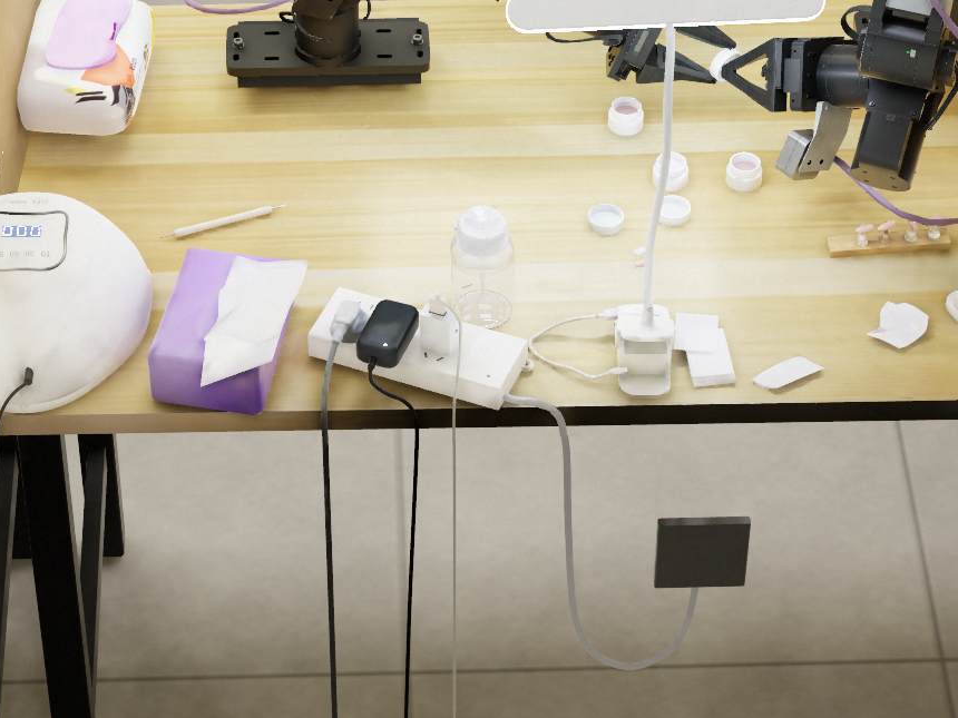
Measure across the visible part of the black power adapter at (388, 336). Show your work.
Actual size ≈ 4.2 cm
Edge pixels: (366, 323), (407, 347)
Size in pixels = √((407 - 366)² + (347 - 323)²) = 48 px
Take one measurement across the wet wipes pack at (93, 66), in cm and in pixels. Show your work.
Actual size ≈ 11.9 cm
Edge pixels: (24, 61), (146, 70)
Size in pixels = √((146 - 24)² + (70 - 61)²) = 122 px
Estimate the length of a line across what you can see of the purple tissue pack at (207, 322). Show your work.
Actual size ≈ 11.1 cm
Edge pixels: (164, 310), (281, 345)
Size in pixels = √((281 - 164)² + (345 - 310)²) = 122 px
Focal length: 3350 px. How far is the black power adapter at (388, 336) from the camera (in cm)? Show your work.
Depth = focal length · actual size / size in pixels = 3350 · 4.2 / 48 = 293.1 cm
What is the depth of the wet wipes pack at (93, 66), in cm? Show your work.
Depth = focal length · actual size / size in pixels = 3350 · 11.9 / 122 = 326.8 cm
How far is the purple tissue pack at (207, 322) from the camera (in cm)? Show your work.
Depth = focal length · actual size / size in pixels = 3350 · 11.1 / 122 = 304.8 cm
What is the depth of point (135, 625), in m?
3.805
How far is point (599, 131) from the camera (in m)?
3.257
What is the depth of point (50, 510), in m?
3.130
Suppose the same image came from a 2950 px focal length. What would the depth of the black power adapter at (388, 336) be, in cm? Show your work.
Depth = focal length · actual size / size in pixels = 2950 · 4.2 / 48 = 258.1 cm
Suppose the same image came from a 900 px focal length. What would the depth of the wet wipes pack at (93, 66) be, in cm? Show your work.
Depth = focal length · actual size / size in pixels = 900 · 11.9 / 122 = 87.8 cm
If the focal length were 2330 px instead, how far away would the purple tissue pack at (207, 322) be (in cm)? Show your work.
Depth = focal length · actual size / size in pixels = 2330 · 11.1 / 122 = 212.0 cm
